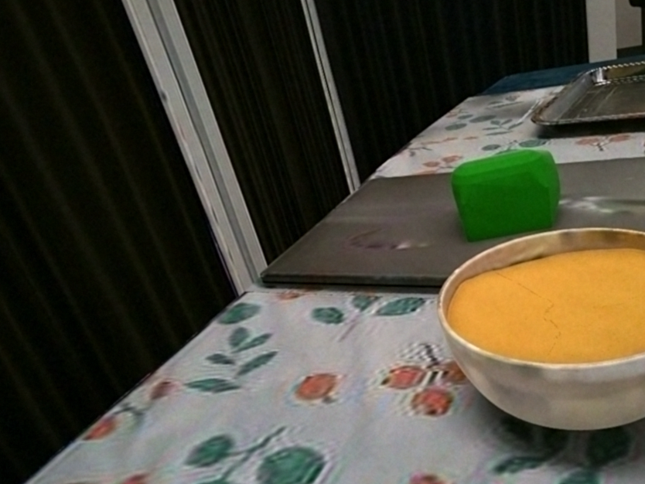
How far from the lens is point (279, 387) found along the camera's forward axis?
34.3 cm

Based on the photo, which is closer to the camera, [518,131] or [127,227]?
[127,227]

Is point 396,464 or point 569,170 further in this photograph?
point 569,170

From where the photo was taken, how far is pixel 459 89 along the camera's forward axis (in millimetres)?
1136

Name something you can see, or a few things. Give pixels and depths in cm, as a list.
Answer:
- bowl (566, 390): 20.9 cm
- green toy block (482, 204): 40.8 cm

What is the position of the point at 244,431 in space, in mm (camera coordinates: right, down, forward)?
(-43, 104, 315)

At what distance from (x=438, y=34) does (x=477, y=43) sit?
0.261ft

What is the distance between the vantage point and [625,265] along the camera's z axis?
0.890 ft

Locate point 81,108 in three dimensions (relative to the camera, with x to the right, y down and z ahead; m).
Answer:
(-0.207, -0.114, 0.525)

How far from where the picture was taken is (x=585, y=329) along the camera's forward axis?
0.807 feet

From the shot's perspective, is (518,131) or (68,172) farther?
(518,131)

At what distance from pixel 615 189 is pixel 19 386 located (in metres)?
0.511

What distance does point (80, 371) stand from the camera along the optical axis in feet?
1.764

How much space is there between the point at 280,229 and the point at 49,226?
308 millimetres

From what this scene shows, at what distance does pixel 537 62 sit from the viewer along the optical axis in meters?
1.134

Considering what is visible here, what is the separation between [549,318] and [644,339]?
0.043m

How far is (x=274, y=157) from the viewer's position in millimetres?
791

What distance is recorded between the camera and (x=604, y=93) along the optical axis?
73.4cm
